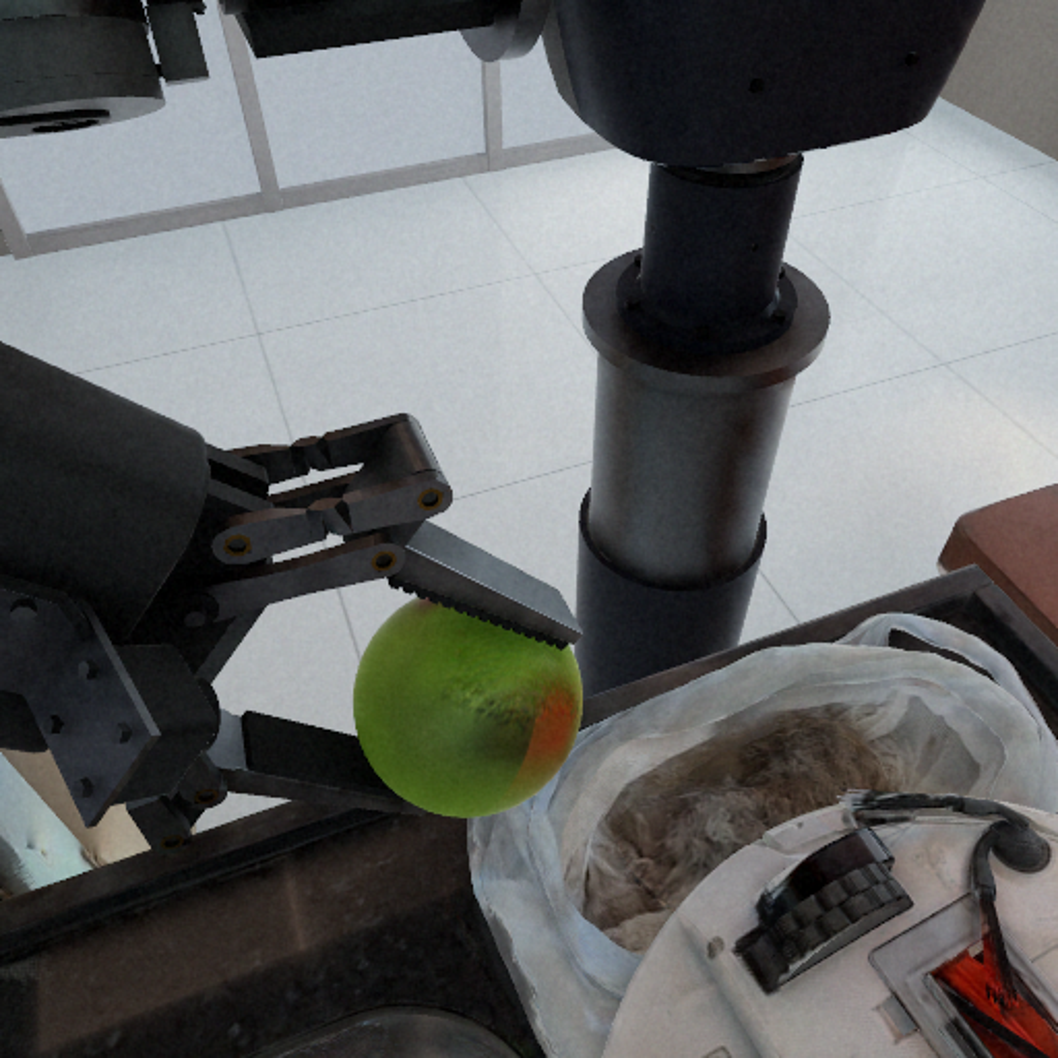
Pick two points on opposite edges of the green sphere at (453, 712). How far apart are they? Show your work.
Actual size ≈ 6.5 cm
Edges: (355, 680), (570, 752)
Size in the image = √((570 − 355)² + (752 − 680)²) = 227 px
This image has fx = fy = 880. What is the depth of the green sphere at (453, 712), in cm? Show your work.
Depth = focal length × actual size / size in the image = 880 × 6.5 / 227 = 25.2 cm
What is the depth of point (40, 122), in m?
0.389
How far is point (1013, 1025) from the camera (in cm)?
36.9
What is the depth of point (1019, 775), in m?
0.484
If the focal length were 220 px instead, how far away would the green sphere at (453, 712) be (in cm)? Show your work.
Depth = focal length × actual size / size in the image = 220 × 6.5 / 227 = 6.3 cm
